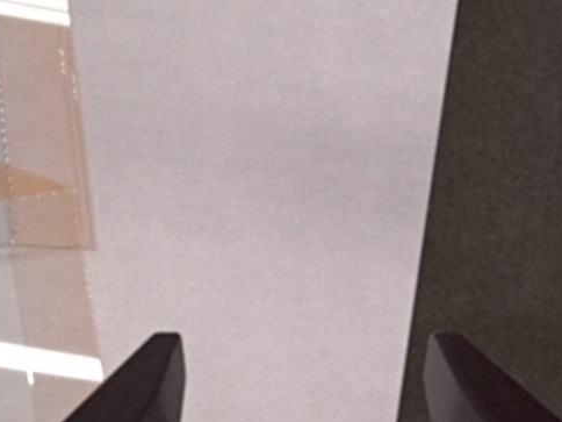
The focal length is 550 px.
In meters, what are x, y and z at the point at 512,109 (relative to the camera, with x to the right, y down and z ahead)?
(0.445, -0.194, 1.060)

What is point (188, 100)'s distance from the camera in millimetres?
346

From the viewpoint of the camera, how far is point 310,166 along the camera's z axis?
0.344 metres

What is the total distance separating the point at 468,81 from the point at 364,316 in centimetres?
84.9

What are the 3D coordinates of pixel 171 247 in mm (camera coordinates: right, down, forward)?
(-67, 22, 338)

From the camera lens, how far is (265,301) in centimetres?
33.6

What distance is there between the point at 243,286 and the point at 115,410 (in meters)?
0.272

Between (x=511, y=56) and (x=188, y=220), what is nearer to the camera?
(x=188, y=220)

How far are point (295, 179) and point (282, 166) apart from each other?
0.011 metres

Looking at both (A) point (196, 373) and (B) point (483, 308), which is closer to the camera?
(A) point (196, 373)

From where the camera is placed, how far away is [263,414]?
0.330 m

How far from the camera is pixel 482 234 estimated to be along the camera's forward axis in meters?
1.038

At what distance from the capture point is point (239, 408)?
1.083 feet

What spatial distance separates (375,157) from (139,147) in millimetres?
146

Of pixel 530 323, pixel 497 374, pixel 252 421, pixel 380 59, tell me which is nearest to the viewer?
pixel 497 374

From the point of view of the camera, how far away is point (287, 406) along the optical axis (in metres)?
0.331

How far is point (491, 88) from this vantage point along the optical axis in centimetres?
106.3

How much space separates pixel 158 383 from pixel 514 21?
1.175 metres

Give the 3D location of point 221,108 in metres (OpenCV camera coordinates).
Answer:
(-0.037, -0.064, 0.346)

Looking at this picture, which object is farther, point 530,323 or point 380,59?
point 530,323

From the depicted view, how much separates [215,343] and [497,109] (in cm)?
90.0

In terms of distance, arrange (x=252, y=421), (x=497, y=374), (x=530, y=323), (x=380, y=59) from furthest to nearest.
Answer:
(x=530, y=323) → (x=380, y=59) → (x=252, y=421) → (x=497, y=374)

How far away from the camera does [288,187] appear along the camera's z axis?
342 millimetres
